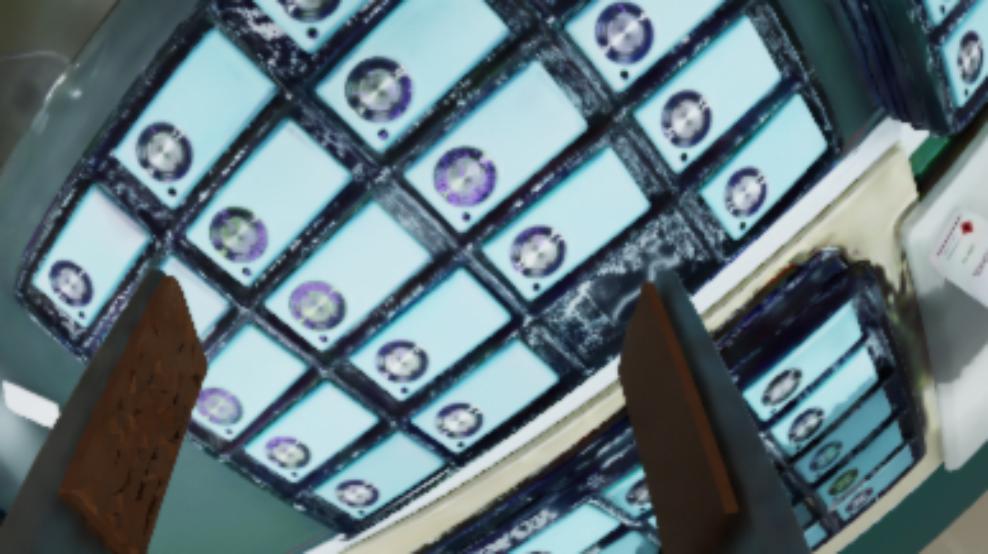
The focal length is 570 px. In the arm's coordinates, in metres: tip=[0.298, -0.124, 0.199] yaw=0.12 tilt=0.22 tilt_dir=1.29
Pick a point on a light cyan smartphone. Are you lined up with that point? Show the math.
Light cyan smartphone: pixel (317, 1)
Spot straight below the gripper: (395, 100)
Offset right in the picture ≈ -0.042 m
Offset up in the picture ≈ 0.059 m
Picture right, in the arm's axes = (cos(yaw), sin(yaw)) = (cos(0.12), sin(0.12)) = (0.993, 0.120)
Picture up, in the arm's axes = (-sin(yaw), cos(yaw)) = (-0.120, 0.993)
Move = offset right × picture right + offset up × picture up = -0.042 × (0.993, 0.120) + 0.059 × (-0.120, 0.993) = (-0.049, 0.054) m
New position = tip + move = (0.298, -0.124) + (-0.049, 0.054) = (0.249, -0.070) m
Distance to move = √((-0.049)² + 0.054²) = 0.073 m
Lined up (within 0.02 m)? 0.073 ≥ 0.02, so no
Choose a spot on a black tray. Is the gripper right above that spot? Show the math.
Black tray: pixel (532, 14)
Spot straight below the gripper: (395, 100)
Offset right in the picture ≈ 0.079 m
Offset up in the picture ≈ 0.051 m
Picture right, in the arm's axes = (cos(yaw), sin(yaw)) = (cos(0.12), sin(0.12)) = (0.993, 0.120)
Picture up, in the arm's axes = (-sin(yaw), cos(yaw)) = (-0.120, 0.993)
Move = offset right × picture right + offset up × picture up = 0.079 × (0.993, 0.120) + 0.051 × (-0.120, 0.993) = (0.072, 0.060) m
New position = tip + move = (0.298, -0.124) + (0.072, 0.060) = (0.370, -0.064) m
Distance to move = √(0.072² + 0.060²) = 0.094 m
Lined up (within 0.02 m)? 0.094 ≥ 0.02, so no
